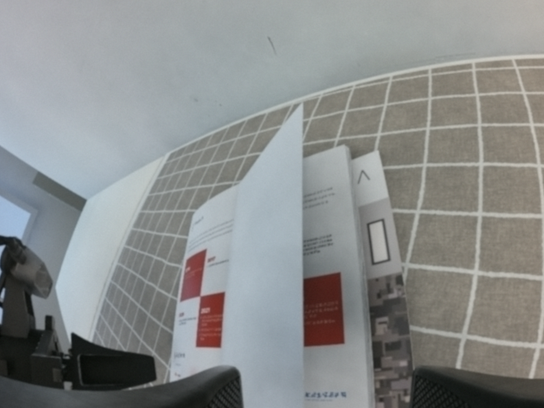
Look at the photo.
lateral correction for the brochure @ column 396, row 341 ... right
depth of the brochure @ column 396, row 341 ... 15 cm
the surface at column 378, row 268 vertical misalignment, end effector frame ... up by 4 cm
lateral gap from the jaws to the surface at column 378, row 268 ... right by 4 cm
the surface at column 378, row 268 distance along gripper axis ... 11 cm
